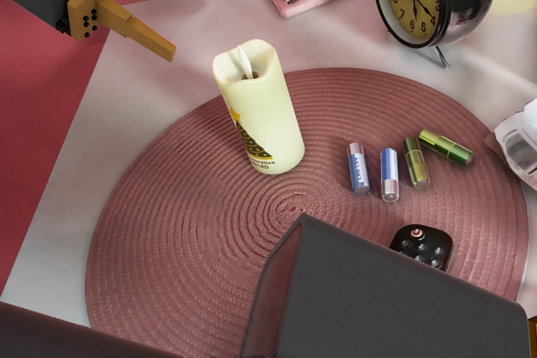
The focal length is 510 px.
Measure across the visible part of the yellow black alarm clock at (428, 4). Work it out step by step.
True size ≈ 11.8 cm
Edges: (376, 4), (491, 4)
Apparent size = 491 − 376 = 115 px
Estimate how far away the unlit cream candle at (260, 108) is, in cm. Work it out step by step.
True size ≈ 5.1 cm
Edges: (233, 120), (289, 96)
Apparent size = √((289 − 233)² + (120 − 96)²) = 61 px
Depth = focal length × true size ÷ apparent size = 510 × 5.1 ÷ 61 = 42.6 cm
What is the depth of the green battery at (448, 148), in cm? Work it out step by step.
True size ≈ 5.1 cm
Edges: (420, 133), (471, 161)
Apparent size = √((471 − 420)² + (161 − 133)²) = 58 px
Depth = focal length × true size ÷ apparent size = 510 × 5.1 ÷ 58 = 44.8 cm
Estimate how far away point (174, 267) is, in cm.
41.7
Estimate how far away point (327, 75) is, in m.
0.537
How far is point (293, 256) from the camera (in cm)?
15.5
